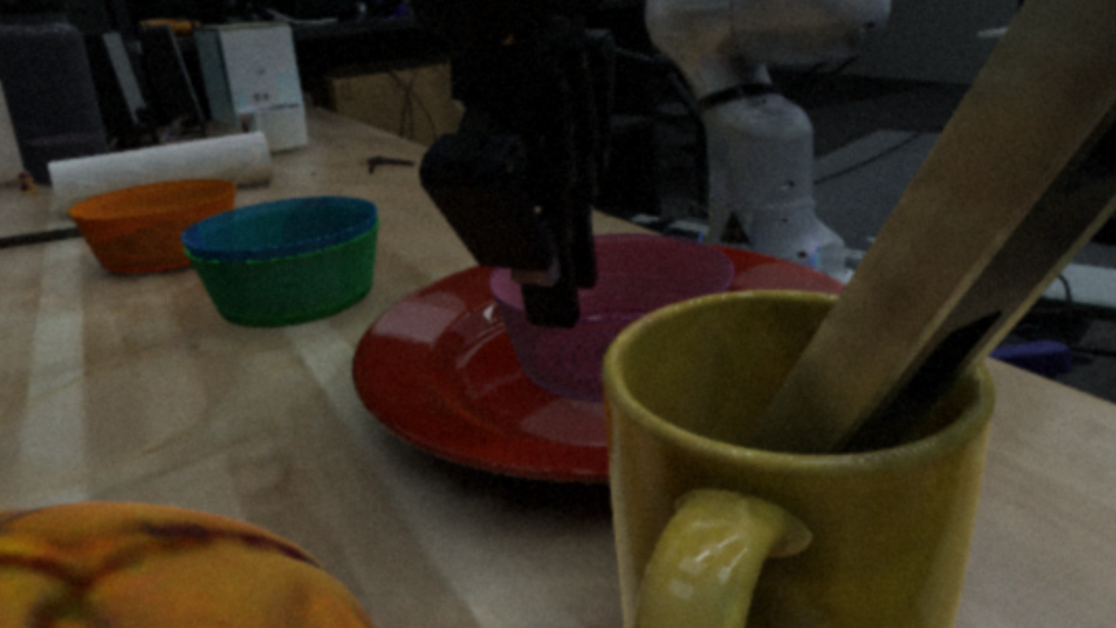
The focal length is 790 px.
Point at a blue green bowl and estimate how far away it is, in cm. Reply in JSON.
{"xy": [238, 236], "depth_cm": 54.0}
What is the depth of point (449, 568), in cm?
27.1
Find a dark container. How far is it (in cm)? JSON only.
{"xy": [38, 92], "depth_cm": 89.2}
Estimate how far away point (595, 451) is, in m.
0.30
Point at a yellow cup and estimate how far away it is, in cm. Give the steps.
Position in the image: (847, 581)
Edge pixels: (613, 523), (963, 583)
Size in the image = √((963 - 613)² + (583 - 523)²) = 355 px
Real size ≈ 7.6 cm
Distance from the camera = focal length · real size / size in the image = 790 · 7.6 / 355 = 16.9 cm
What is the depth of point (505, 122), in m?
0.25
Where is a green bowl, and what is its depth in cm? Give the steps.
Position in the image: (259, 293)
Edge pixels: (206, 291), (372, 266)
Size in the image = √((372 - 206)² + (291 - 266)²) = 168 px
Real size ≈ 9.8 cm
Distance from the camera = focal length · real size / size in the image = 790 · 9.8 / 168 = 46.1 cm
